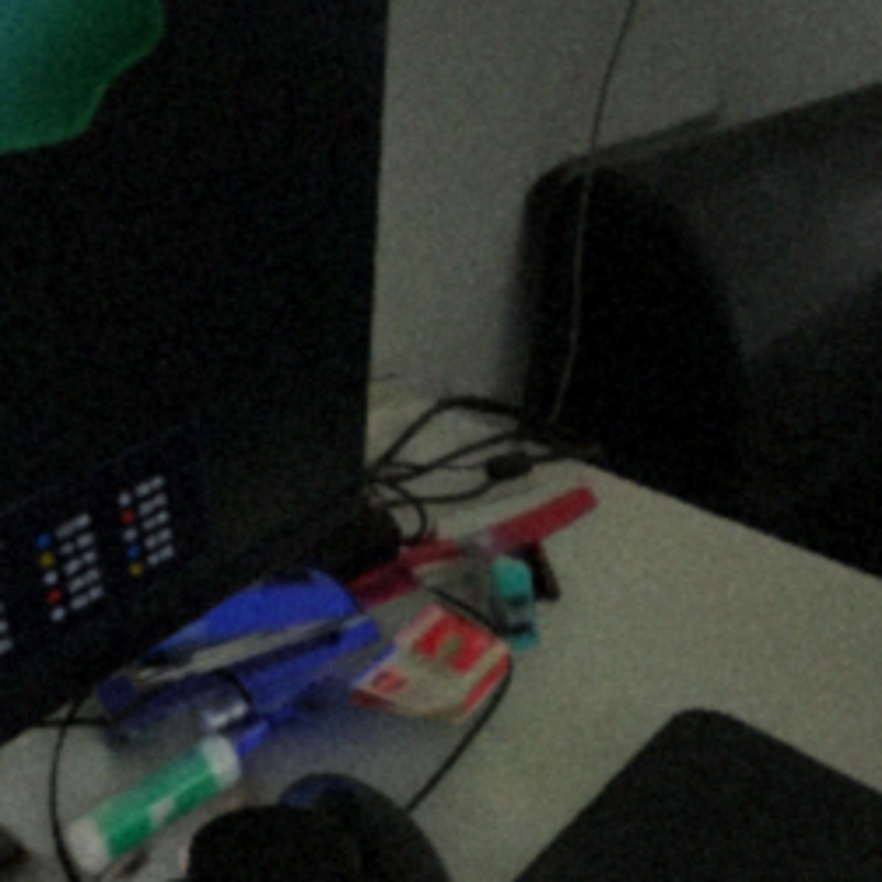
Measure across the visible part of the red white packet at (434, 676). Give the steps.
True size ≈ 4.9 cm
Edges: (392, 641), (473, 710)
Apparent size = √((473 − 392)² + (710 − 641)²) = 106 px
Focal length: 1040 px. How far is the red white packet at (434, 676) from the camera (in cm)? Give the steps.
Depth = focal length × true size / apparent size = 1040 × 4.9 / 106 = 48.1 cm
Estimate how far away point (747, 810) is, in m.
0.41
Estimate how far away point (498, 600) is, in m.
0.49
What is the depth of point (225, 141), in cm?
30.5
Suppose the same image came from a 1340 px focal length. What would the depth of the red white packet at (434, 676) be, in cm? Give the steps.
Depth = focal length × true size / apparent size = 1340 × 4.9 / 106 = 61.9 cm
